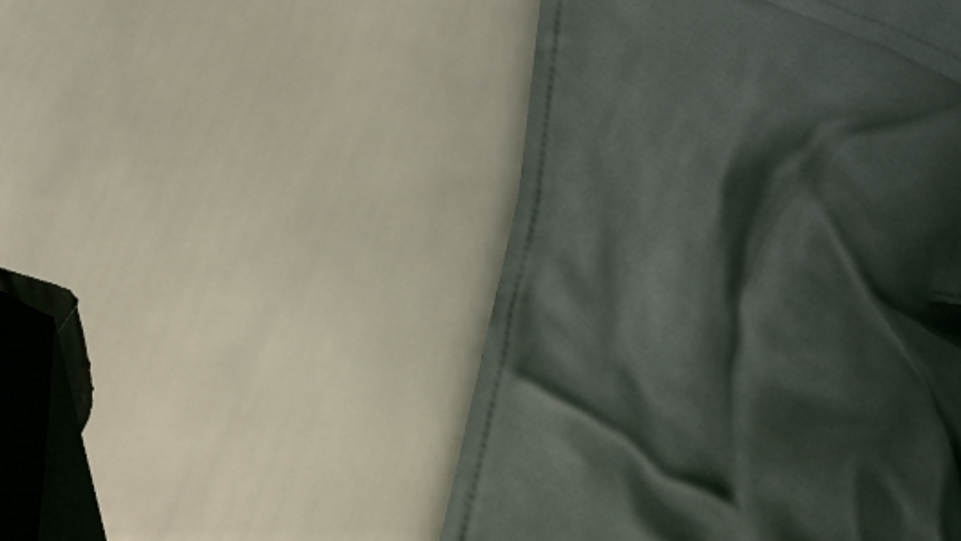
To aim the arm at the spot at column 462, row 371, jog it 1.6 centimeters to the left and 11.8 centimeters down.
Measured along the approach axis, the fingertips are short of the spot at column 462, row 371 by 13.4 centimeters.
